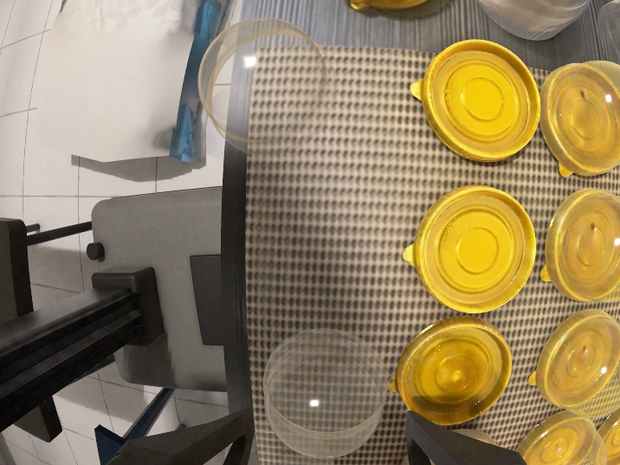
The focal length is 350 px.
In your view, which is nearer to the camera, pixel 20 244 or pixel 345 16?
pixel 345 16

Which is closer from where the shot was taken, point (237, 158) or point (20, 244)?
point (237, 158)

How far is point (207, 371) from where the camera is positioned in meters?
0.743

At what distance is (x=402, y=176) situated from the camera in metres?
0.176

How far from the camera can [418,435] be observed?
119mm

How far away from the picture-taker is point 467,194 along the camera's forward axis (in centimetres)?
16.5

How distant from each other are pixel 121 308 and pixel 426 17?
0.672 m

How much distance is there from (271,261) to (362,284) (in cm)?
4.9

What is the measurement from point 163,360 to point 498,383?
2.516 ft

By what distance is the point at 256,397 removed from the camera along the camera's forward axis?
19.6 centimetres

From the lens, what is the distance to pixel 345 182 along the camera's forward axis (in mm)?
179

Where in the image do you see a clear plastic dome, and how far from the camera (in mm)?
(315, 387), 146 mm

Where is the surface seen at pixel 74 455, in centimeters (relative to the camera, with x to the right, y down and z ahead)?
(-102.9, 94.1, 106.9)

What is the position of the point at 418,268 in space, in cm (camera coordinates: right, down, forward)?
(5.5, 1.9, 17.4)

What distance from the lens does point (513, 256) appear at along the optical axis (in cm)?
17.0

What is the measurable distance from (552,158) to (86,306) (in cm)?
64.4

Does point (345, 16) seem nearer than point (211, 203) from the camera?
Yes

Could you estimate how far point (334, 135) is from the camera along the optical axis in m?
0.177
